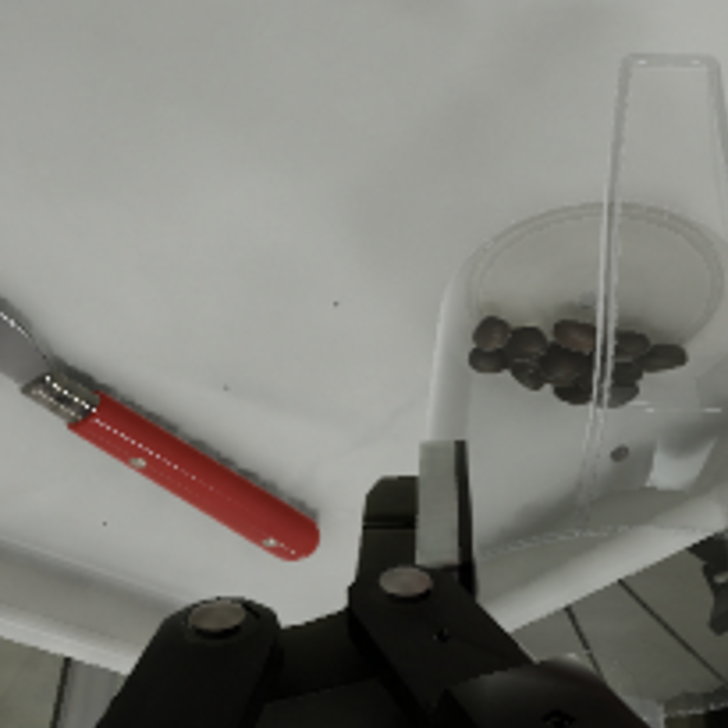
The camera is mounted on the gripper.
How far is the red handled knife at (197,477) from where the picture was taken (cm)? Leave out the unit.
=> 31.5
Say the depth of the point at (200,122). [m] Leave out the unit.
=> 0.231
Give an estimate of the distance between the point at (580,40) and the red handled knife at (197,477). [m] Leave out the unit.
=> 0.159
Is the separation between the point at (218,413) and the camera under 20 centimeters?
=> No.
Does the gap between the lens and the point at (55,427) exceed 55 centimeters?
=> No.
